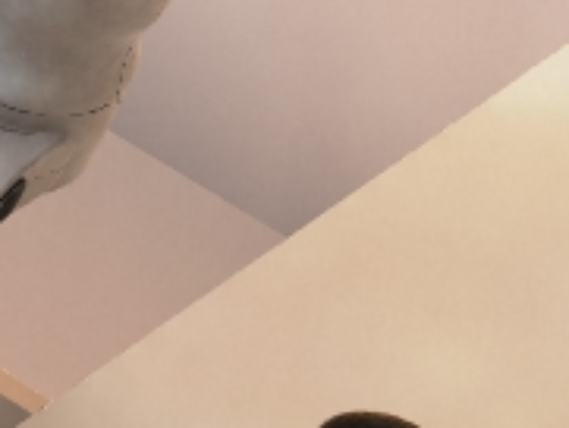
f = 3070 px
Prompt: Tell me the distance from the viewpoint to pixel 227,391. I need it in feet.
Response: 4.3 feet

Prompt: I'd like to know the distance between pixel 111,316 and pixel 161,259. I need it in feet.
Response: 0.4 feet

Prompt: Find the depth of pixel 111,316. I need it in feet.
Response: 9.2 feet

Prompt: So how far away from us is pixel 108,190 in this picture? I need it in feet.
Response: 9.7 feet

Prompt: Give me the depth of pixel 14,275. I need it in feet.
Response: 9.2 feet

Prompt: Is pixel 268,259 in front of pixel 117,29, as seen from the camera?
Response: no

Prompt: Estimate the camera's range to pixel 161,259. I need it in feet.
Response: 9.4 feet

